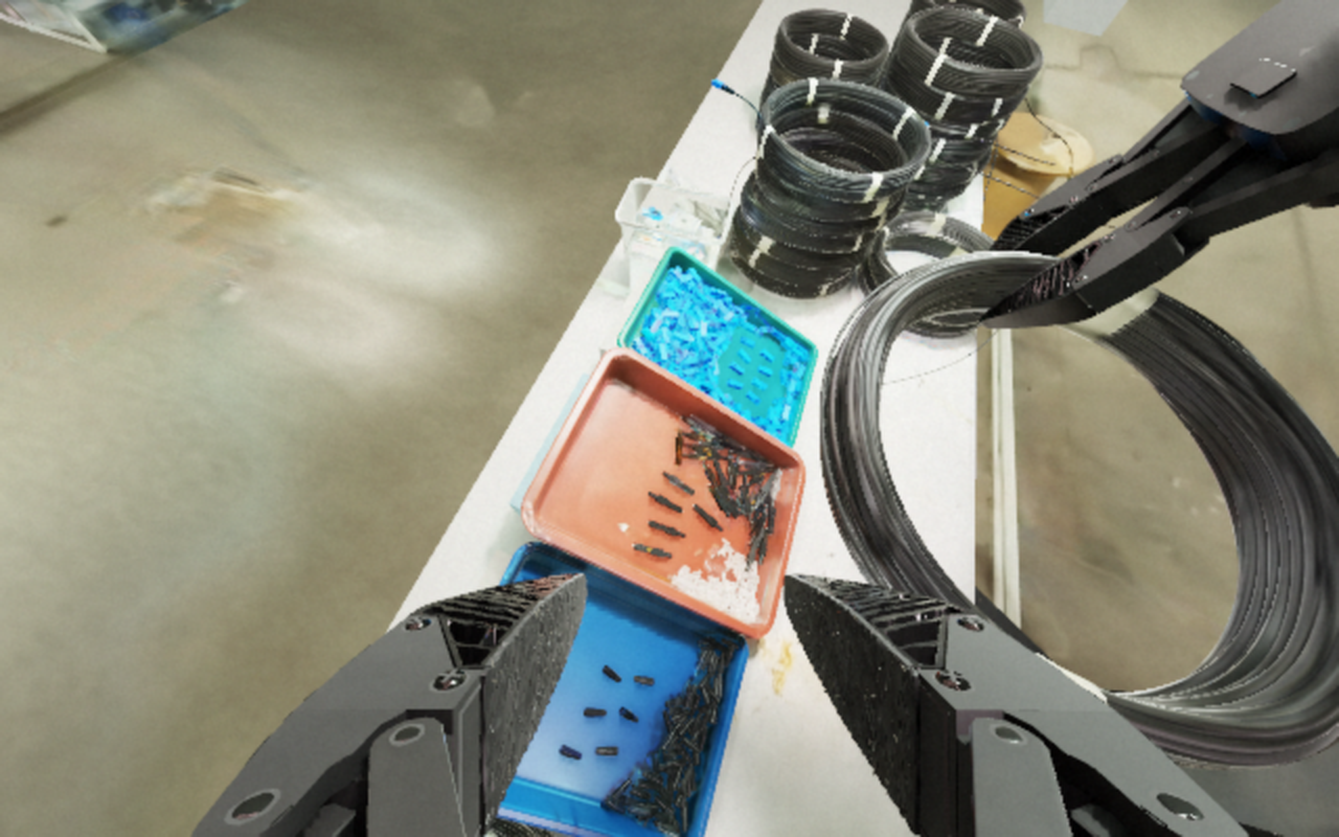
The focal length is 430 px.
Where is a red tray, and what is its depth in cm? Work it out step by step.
Location: (611, 425)
Edge pixels: (636, 585), (725, 406)
Size in the image = sqrt((725 - 636)^2 + (585 - 406)^2) = 200 px
Actual size: about 27.1 cm
Distance = focal length * actual size / size in the image = 430 * 27.1 / 200 = 58.3 cm
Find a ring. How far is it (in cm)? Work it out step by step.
Location: (1026, 51)
Edge pixels: (899, 34), (1037, 73)
Size in the image = sqrt((1037 - 899)^2 + (73 - 34)^2) = 143 px
Actual size: about 25.1 cm
Distance = focal length * actual size / size in the image = 430 * 25.1 / 143 = 75.5 cm
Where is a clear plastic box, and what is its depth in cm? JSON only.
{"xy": [708, 220], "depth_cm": 76.4}
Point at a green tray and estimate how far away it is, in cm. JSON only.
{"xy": [685, 262], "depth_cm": 70.3}
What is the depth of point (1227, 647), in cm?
21.4
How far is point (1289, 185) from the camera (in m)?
0.186
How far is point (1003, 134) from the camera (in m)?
1.443
